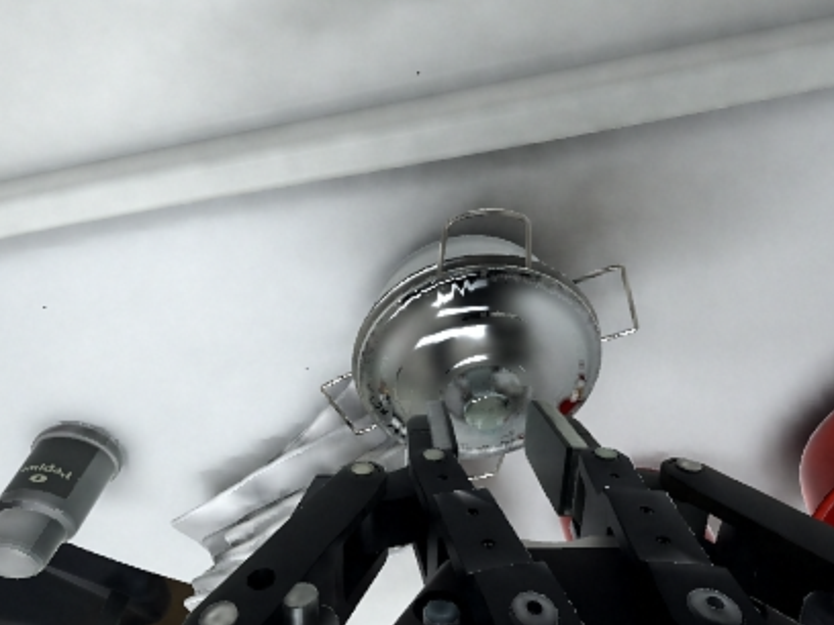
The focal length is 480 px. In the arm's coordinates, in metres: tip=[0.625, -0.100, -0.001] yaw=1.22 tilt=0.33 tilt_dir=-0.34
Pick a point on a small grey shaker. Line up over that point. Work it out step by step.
Small grey shaker: at (54, 478)
Where the gripper would land: (481, 411)
Offset right in the picture: about -0.199 m
Offset up in the picture: about -0.070 m
Picture right, in the arm's axes = (cos(yaw), sin(yaw)) = (cos(1.22), sin(1.22)) = (0.344, 0.939)
Picture up, in the arm's axes = (-sin(yaw), cos(yaw)) = (-0.939, 0.344)
Move = offset right * picture right + offset up * picture up = -0.199 * (0.344, 0.939) + (-0.070) * (-0.939, 0.344) = (-0.003, -0.211) m
Goal = tip + move = (0.625, -0.100) + (-0.003, -0.211) = (0.622, -0.311) m
Distance to move = sqrt((-0.003)^2 + (-0.211)^2) = 0.211 m
Lined up before the move (within 0.02 m)? 0.211 >= 0.02, so no
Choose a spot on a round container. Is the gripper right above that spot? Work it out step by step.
Round container: at (426, 260)
Where the gripper would land: (481, 411)
Offset right in the picture: about -0.019 m
Offset up in the picture: about 0.037 m
Picture right, in the arm's axes = (cos(yaw), sin(yaw)) = (cos(1.22), sin(1.22)) = (0.344, 0.939)
Picture up, in the arm's axes = (-sin(yaw), cos(yaw)) = (-0.939, 0.344)
Move = offset right * picture right + offset up * picture up = -0.019 * (0.344, 0.939) + 0.037 * (-0.939, 0.344) = (-0.041, -0.005) m
Goal = tip + move = (0.625, -0.100) + (-0.041, -0.005) = (0.584, -0.105) m
Distance to move = sqrt((-0.041)^2 + (-0.005)^2) = 0.041 m
Lined up (within 0.02 m)? 0.041 >= 0.02, so no
